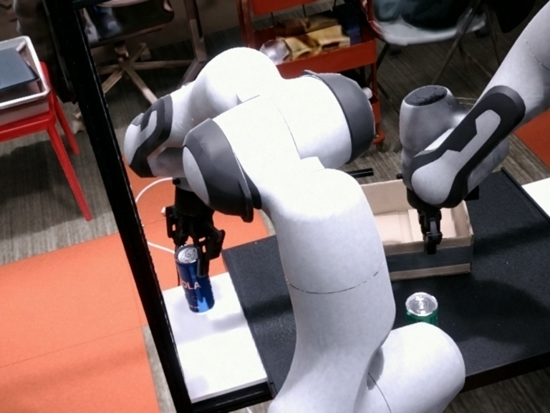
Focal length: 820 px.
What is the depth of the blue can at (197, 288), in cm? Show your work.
Real size ≈ 13.9 cm
Edge pixels: (185, 244), (205, 313)
Size in the image = sqrt((205 - 185)^2 + (313 - 244)^2) = 72 px
Distance from the camera = focal length * real size / size in the image = 820 * 13.9 / 72 = 158.3 cm
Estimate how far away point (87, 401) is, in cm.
242.5
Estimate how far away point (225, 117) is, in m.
0.886
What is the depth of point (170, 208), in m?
1.485
